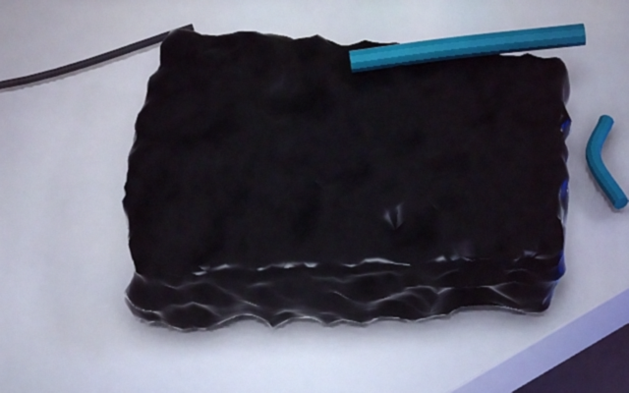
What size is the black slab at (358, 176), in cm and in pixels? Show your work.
Actual size ≈ 18.8 cm
Edge pixels: (125, 179), (568, 174)
Apparent size = √((568 − 125)² + (179 − 174)²) = 443 px
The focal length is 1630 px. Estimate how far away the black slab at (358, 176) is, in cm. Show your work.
Distance from the camera = focal length × actual size ÷ apparent size = 1630 × 18.8 ÷ 443 = 69.2 cm
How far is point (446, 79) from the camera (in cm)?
72.0
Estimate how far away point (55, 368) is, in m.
0.697
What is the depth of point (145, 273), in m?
0.669
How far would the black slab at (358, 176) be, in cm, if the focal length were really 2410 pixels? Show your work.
Distance from the camera = focal length × actual size ÷ apparent size = 2410 × 18.8 ÷ 443 = 102.3 cm
